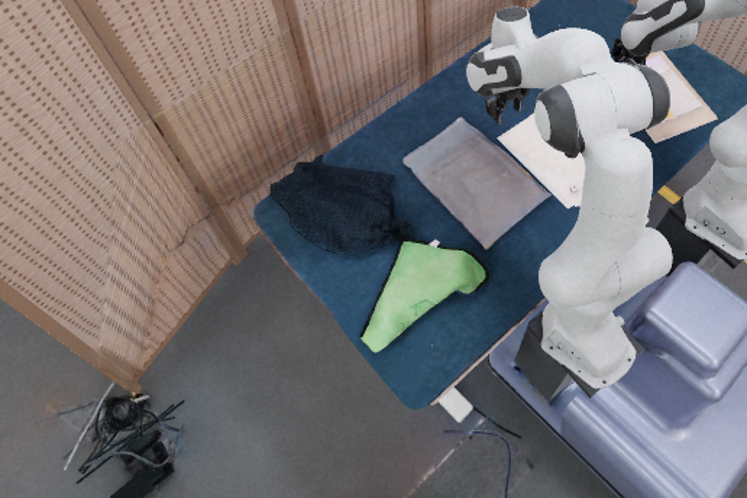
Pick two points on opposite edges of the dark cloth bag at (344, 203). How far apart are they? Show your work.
True size ≈ 27.8 cm
Edges: (289, 221), (390, 189)
Size in the image = √((390 − 289)² + (221 − 189)²) = 106 px
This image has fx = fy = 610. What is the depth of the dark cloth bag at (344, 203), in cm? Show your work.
Distance from the camera = focal length × true size / size in the image = 610 × 27.8 / 106 = 160.0 cm
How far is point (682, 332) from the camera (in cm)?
142.1
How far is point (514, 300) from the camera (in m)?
1.488
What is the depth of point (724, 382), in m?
1.433
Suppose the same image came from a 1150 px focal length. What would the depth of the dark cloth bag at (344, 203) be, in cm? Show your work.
Distance from the camera = focal length × true size / size in the image = 1150 × 27.8 / 106 = 301.6 cm
